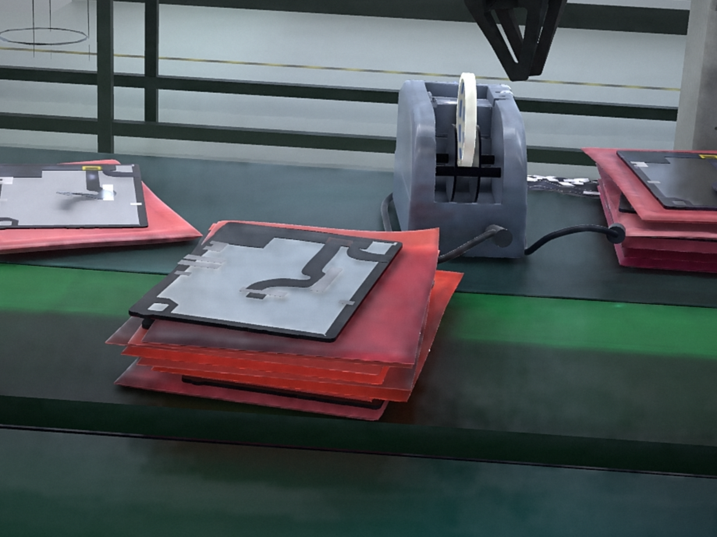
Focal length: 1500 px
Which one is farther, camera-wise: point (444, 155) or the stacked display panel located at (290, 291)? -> point (444, 155)
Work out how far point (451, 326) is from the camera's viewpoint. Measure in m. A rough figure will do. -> 1.3 meters
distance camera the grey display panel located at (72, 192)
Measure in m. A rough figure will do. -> 1.5 meters
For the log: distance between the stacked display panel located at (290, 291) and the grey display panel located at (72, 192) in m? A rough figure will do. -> 0.5 meters
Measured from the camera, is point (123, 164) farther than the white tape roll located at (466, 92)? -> yes
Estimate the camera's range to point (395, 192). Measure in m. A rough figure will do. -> 1.6 meters
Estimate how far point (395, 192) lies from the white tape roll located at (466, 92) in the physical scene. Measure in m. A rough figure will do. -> 0.2 meters
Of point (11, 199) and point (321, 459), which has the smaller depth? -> point (321, 459)
